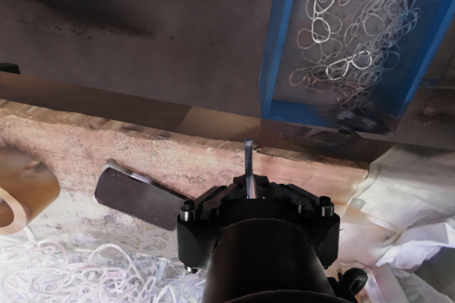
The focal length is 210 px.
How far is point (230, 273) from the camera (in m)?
0.066
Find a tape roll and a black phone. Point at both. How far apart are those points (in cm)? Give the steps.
Tape roll: pixel (20, 179), depth ≈ 25.5 cm
Black phone: pixel (162, 212), depth ≈ 31.4 cm
Gap in the image plane ≈ 16.3 cm
Depth gap = 31.4 − 25.5 = 5.9 cm
Straight-line distance = √(gap in the image plane² + depth gap²) = √(16.3² + 5.9²) = 17.3 cm
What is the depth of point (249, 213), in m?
0.122
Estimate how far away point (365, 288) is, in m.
0.402
